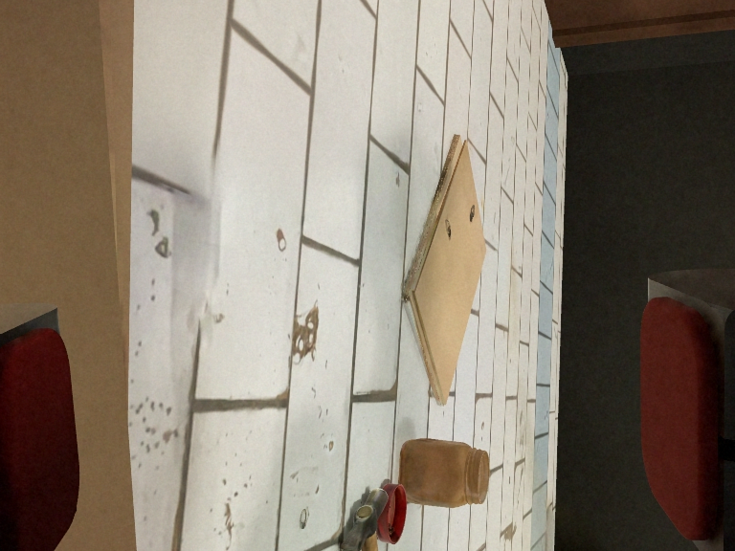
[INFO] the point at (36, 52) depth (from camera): 25.0 cm
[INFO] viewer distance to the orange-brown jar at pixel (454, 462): 80.8 cm
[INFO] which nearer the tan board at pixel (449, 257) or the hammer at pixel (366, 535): the hammer
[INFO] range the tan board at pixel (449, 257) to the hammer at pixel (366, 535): 41.5 cm
